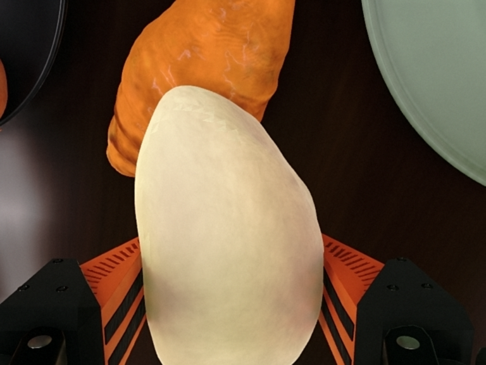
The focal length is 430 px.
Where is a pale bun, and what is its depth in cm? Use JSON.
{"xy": [256, 228], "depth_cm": 12.0}
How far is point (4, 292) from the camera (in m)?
0.36
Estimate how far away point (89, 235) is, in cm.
31.0
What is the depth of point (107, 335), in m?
0.11
